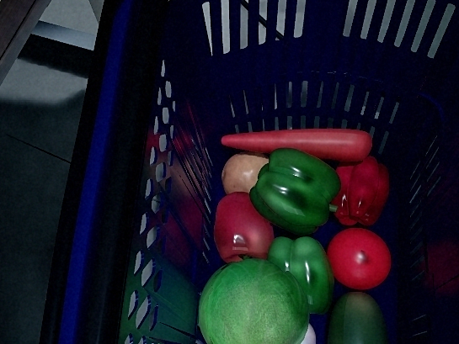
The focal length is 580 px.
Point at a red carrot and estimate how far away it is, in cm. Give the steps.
Pixel: (335, 150)
Edge pixels: (223, 145), (372, 145)
Span in the image = 372 - 223 = 149 px
Real span ≈ 16.0 cm
Distance from the camera = focal length · real span / span in the image = 580 · 16.0 / 149 = 62.3 cm
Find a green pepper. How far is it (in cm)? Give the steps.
Pixel: (296, 172)
Edge pixels: (258, 172), (336, 211)
Span in the image = √((336 - 258)² + (211 - 172)²) = 87 px
Real span ≈ 9.3 cm
Distance from the camera = focal length · real span / span in the image = 580 · 9.3 / 87 = 62.0 cm
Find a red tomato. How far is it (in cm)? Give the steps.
Pixel: (359, 254)
Edge pixels: (349, 227), (369, 288)
Span in the image = √((369 - 349)² + (288 - 227)²) = 64 px
Real span ≈ 6.7 cm
Distance from the camera = focal length · real span / span in the image = 580 · 6.7 / 64 = 60.7 cm
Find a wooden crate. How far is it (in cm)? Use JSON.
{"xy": [7, 12], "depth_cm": 28.9}
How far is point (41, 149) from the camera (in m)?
0.808
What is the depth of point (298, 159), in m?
0.609
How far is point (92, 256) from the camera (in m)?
0.366
